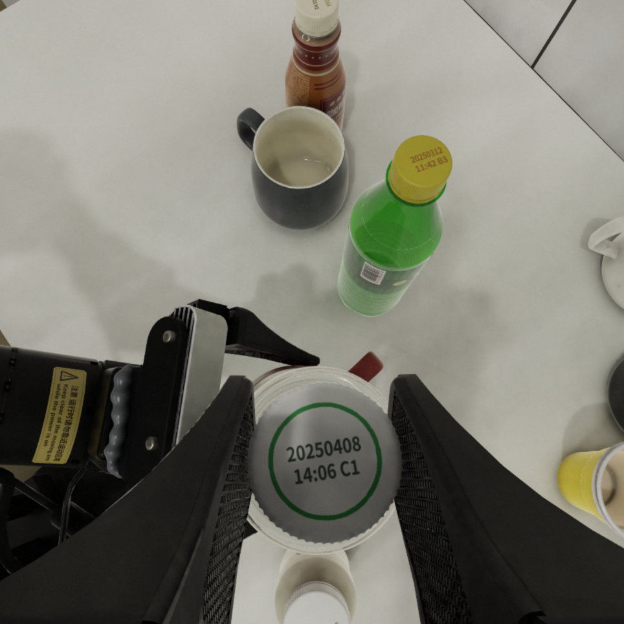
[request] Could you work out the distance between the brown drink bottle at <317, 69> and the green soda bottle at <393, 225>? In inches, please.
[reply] 8 in.
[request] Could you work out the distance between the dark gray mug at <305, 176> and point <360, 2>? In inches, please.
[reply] 9 in.
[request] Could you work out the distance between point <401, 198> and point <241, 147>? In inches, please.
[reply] 12 in.
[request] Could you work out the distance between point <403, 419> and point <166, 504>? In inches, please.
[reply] 2 in.
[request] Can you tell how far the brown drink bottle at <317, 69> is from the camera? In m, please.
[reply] 0.41 m.
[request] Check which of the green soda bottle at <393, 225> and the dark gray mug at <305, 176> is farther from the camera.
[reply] The dark gray mug.
